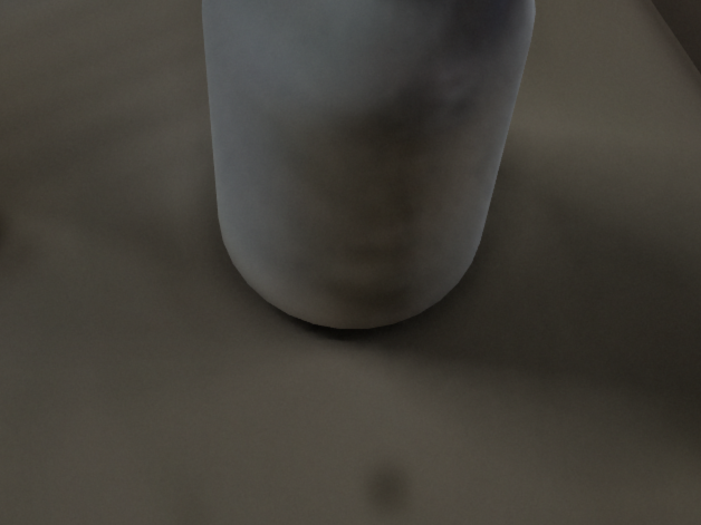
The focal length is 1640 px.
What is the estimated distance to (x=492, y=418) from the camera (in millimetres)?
238

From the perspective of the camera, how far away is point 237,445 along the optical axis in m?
0.235

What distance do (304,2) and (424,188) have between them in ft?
0.105

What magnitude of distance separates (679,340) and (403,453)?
0.045 m

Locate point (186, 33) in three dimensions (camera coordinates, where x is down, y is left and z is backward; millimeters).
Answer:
(-37, 26, -264)

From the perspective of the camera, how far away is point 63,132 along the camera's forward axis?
0.256 metres

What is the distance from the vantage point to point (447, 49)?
182mm

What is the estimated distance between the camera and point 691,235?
9.89 inches

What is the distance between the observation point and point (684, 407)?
0.240m

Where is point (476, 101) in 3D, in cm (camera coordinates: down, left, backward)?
(-1.8, -1.4, -19.0)

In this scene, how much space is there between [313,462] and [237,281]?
3.0 cm

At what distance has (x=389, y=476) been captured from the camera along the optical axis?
23.4 centimetres

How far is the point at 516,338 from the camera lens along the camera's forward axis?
0.799 feet

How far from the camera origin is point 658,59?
264 mm

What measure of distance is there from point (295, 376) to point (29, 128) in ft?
0.192

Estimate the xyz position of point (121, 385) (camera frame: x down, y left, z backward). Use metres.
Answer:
(0.018, 0.033, -0.238)
